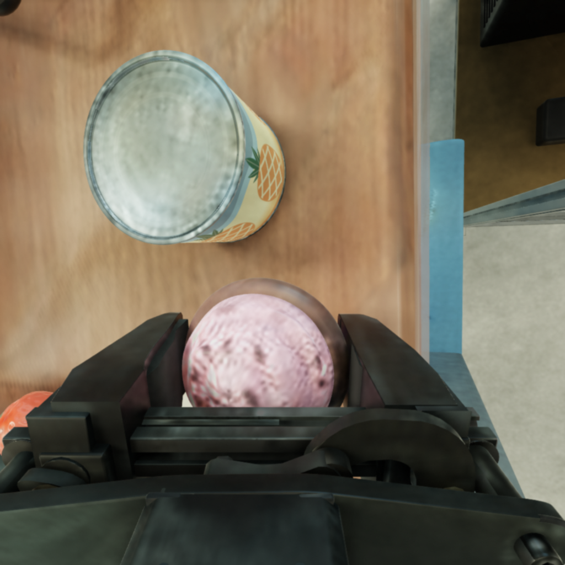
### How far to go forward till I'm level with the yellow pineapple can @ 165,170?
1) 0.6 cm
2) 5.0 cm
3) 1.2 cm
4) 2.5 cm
4

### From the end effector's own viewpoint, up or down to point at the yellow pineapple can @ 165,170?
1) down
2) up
2

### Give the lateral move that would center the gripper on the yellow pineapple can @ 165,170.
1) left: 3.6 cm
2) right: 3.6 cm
1

